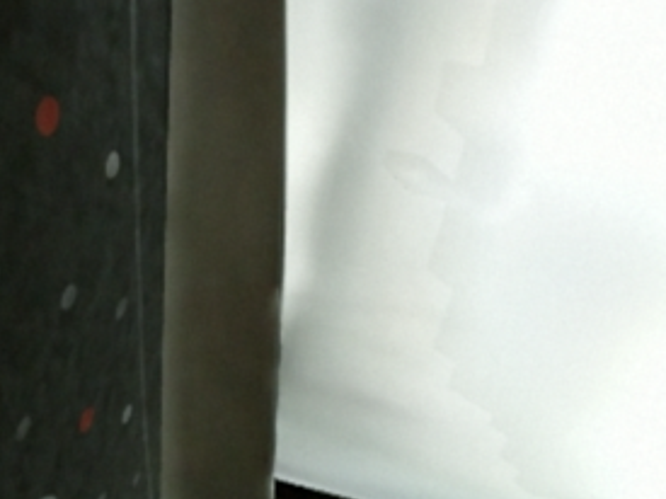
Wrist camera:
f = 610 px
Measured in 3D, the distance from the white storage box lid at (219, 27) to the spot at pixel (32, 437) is 0.152 metres.
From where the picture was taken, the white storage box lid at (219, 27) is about 0.098 metres away.
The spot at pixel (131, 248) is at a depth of 0.223 metres.
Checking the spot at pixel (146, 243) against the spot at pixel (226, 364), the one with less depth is the spot at pixel (226, 364).
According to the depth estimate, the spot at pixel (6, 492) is 0.168 metres from the camera.
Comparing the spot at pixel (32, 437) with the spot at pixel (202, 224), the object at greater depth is the spot at pixel (32, 437).
